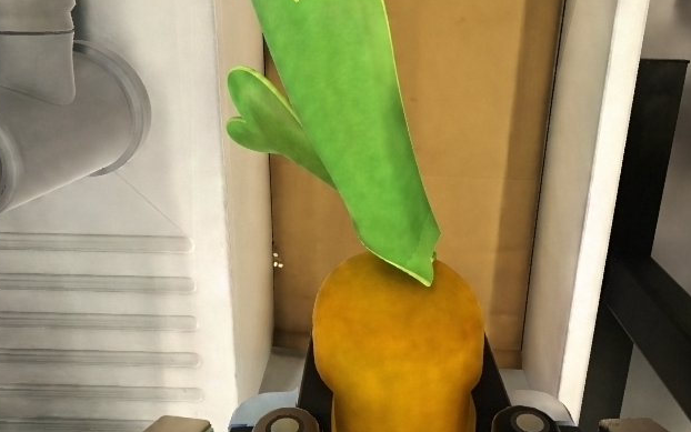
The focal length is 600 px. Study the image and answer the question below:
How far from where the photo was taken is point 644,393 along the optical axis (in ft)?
3.052

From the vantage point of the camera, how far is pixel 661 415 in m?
0.943

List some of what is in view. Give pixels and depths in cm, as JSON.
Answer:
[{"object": "carrot", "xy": [396, 299], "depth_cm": 11.2}]

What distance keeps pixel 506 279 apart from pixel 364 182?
256 mm

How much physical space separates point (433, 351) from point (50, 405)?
0.235 meters

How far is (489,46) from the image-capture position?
29.2 cm

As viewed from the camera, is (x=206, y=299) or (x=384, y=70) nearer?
(x=384, y=70)

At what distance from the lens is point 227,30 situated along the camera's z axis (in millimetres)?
244

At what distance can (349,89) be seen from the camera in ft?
0.329

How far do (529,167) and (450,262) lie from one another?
7.0cm

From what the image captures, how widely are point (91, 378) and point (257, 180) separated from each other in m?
0.119

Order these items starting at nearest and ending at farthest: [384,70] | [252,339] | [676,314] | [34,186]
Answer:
[384,70], [34,186], [252,339], [676,314]

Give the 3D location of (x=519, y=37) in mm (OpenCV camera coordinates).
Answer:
(86, -88, 289)

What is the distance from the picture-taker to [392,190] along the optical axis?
103 millimetres

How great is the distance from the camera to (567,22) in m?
0.278

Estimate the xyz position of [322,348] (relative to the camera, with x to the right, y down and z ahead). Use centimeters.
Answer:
(-0.4, 2.6, 11.9)

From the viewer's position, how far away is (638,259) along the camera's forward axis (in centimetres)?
77.2

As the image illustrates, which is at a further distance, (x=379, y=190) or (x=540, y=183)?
(x=540, y=183)
